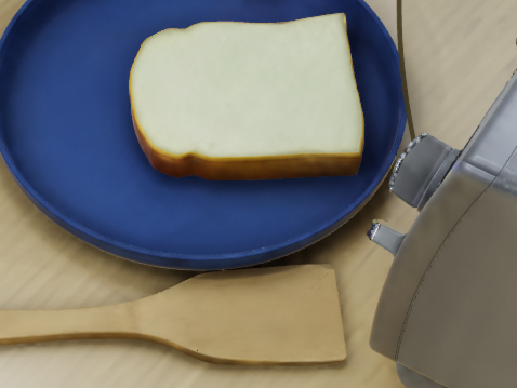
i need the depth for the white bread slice around 1214 millimetres
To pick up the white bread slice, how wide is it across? around 133 millimetres
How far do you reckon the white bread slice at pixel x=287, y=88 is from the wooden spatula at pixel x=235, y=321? around 154 millimetres
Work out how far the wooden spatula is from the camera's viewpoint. around 1133 millimetres
